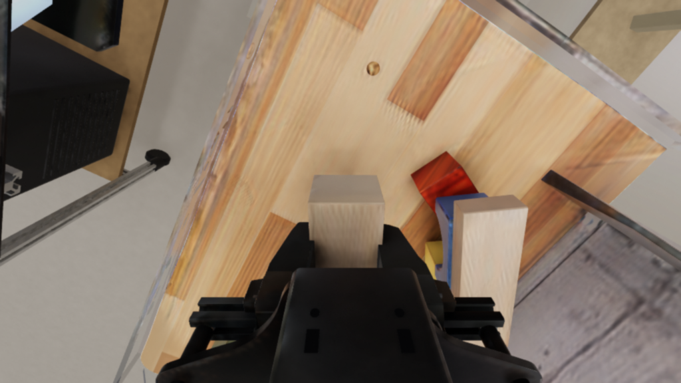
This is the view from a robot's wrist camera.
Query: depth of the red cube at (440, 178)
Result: 0.180 m
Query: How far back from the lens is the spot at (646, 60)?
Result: 0.647 m
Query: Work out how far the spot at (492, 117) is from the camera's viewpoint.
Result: 0.193 m
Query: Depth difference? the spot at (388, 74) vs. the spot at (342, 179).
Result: 0.051 m
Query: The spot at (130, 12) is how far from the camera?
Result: 0.496 m
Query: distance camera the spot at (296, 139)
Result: 0.202 m
